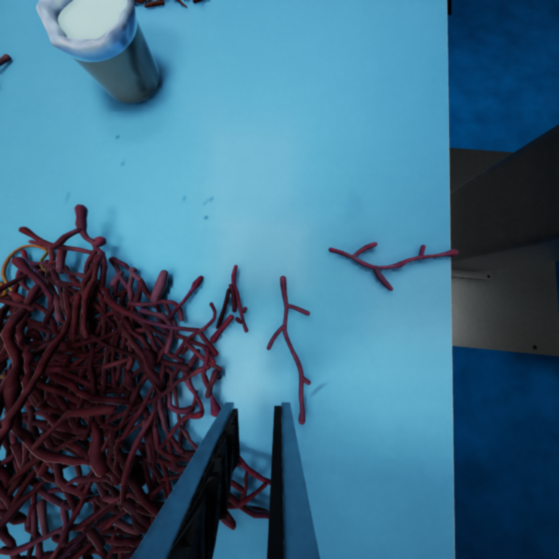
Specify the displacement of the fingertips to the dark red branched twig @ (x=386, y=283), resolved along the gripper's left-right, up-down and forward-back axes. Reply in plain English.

Should be 8.1 centimetres to the right, 6.5 centimetres up and 3.7 centimetres forward.

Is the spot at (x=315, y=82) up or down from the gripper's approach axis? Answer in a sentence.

In the gripper's frame, pointing straight at the spot at (x=315, y=82) requires the gripper to move up.

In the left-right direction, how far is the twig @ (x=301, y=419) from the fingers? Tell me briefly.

2.3 centimetres to the right or so.

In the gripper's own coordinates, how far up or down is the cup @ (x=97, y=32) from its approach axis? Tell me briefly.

Around 21.9 centimetres up, I think.

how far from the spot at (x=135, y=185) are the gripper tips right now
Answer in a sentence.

I estimate 17.6 centimetres.

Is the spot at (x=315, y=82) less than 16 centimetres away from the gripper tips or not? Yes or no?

No

